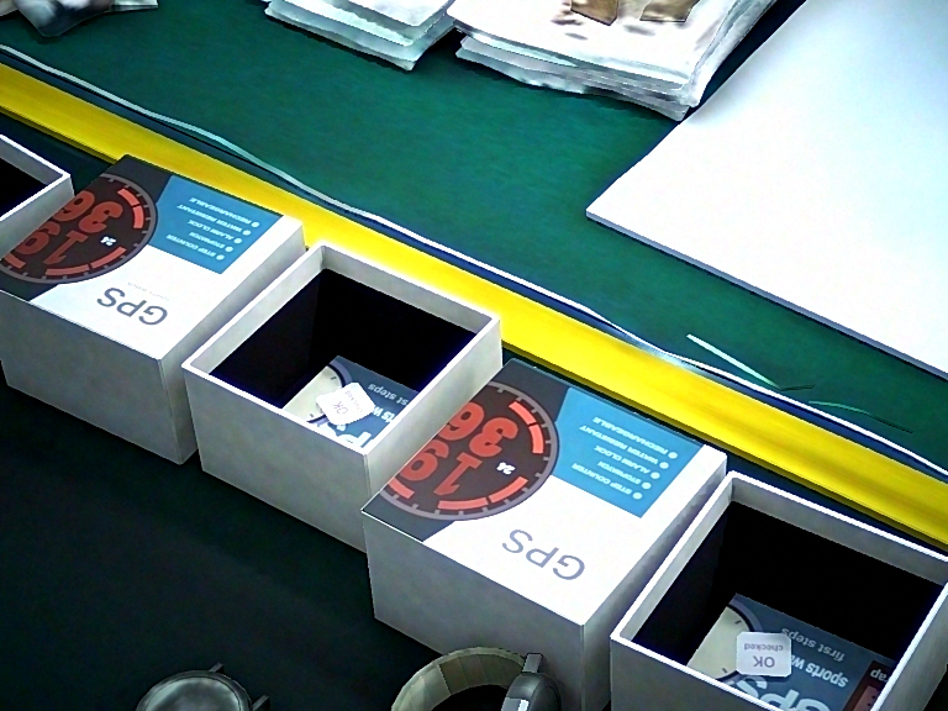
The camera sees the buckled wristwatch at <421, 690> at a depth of 77.9 cm.
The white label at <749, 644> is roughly 2.0 cm across.
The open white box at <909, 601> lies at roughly 77.5 cm from the camera.
